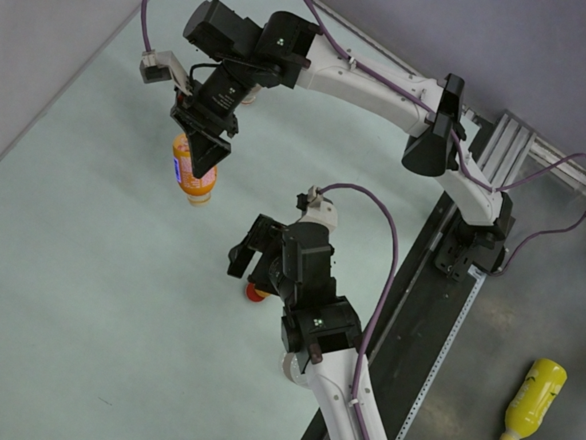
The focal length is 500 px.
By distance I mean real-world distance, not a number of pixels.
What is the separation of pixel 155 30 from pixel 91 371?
2.123 feet

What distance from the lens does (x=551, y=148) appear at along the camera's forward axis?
1.13 m

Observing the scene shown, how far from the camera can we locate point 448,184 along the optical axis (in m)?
0.79

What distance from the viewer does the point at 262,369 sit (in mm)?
898

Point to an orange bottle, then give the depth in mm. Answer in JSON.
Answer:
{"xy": [198, 188], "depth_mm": 788}

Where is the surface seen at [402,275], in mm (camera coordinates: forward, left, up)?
(1011, -219, -112)

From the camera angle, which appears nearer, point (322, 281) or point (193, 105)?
point (322, 281)

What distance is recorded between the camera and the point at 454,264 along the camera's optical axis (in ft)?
3.13

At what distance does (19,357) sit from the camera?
821 millimetres

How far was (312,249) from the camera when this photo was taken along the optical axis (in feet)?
1.89

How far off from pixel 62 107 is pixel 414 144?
0.64m

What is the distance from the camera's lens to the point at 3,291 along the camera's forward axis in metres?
0.84

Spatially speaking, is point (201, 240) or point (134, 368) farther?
point (201, 240)

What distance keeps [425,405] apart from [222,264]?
1.524ft

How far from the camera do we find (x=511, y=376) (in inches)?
39.21

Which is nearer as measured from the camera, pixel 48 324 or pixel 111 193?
pixel 48 324

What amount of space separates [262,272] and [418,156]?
0.27 meters

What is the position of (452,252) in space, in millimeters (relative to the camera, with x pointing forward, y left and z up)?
(991, -314, -64)
